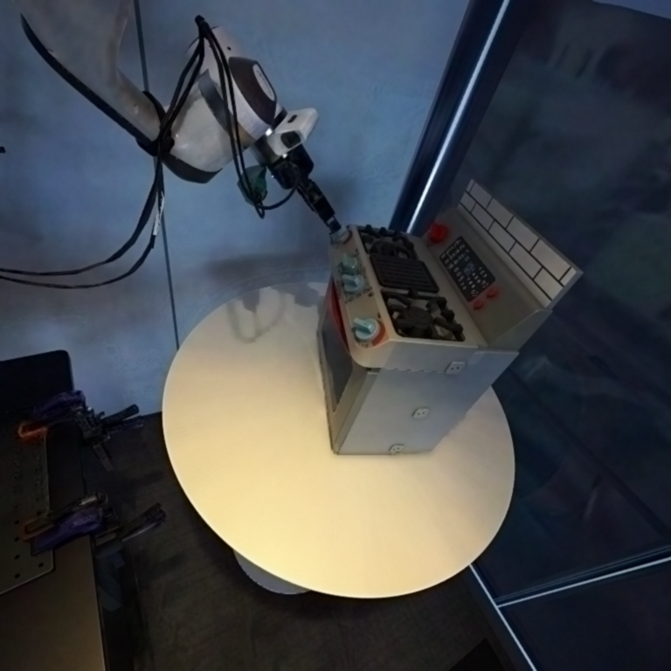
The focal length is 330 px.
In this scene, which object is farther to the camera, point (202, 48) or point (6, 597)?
point (6, 597)

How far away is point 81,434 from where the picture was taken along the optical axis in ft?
2.134

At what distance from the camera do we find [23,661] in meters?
0.409

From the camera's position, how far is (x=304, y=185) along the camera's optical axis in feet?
1.963

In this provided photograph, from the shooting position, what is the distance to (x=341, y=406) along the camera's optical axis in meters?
0.662

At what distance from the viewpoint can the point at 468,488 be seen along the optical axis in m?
0.750

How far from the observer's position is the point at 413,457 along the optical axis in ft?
2.541

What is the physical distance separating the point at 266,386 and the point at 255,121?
56.6 cm

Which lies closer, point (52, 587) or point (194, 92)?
point (194, 92)

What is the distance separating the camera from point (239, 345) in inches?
35.21

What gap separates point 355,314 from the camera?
22.03 inches

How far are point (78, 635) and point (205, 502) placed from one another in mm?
218

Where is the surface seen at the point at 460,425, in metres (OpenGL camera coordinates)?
(0.335, -0.241, -0.876)

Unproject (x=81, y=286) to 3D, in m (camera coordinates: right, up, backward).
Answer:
(-0.329, 0.064, -0.425)

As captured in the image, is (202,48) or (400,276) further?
(400,276)

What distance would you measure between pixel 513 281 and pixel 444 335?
14.2 centimetres

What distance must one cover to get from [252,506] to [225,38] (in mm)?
754

